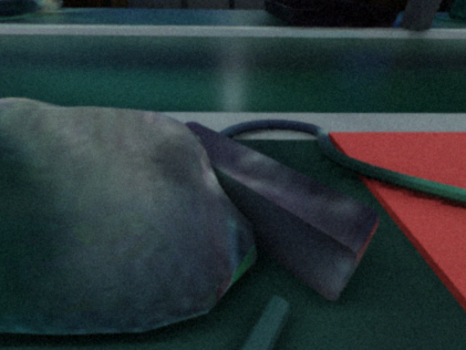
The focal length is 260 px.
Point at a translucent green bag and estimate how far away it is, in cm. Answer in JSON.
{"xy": [43, 251], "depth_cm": 5.4}
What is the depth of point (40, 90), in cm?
24.3
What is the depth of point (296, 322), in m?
0.067
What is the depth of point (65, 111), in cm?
7.4
